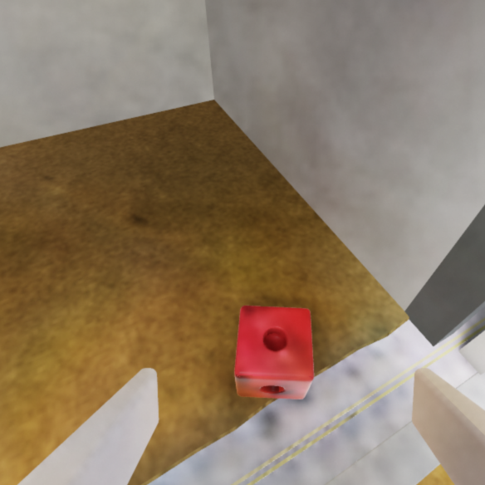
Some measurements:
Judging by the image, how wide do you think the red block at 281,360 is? Just about 3.4 cm.
